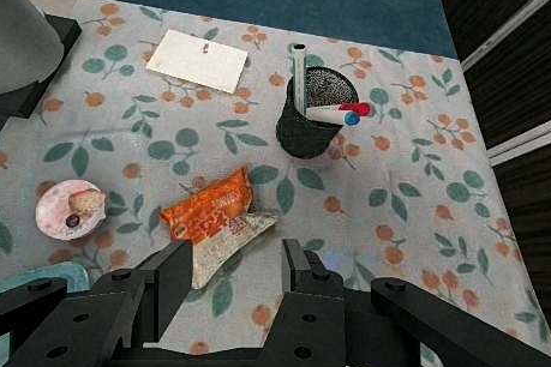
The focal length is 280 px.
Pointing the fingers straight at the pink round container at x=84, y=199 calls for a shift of 184mm to the left and 1mm up.
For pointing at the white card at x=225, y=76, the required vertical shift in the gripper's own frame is up.
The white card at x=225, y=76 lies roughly 366mm from the fingertips.
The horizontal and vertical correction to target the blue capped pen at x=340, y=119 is 93mm to the right and 88mm up.
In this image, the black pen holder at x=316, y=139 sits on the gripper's right.
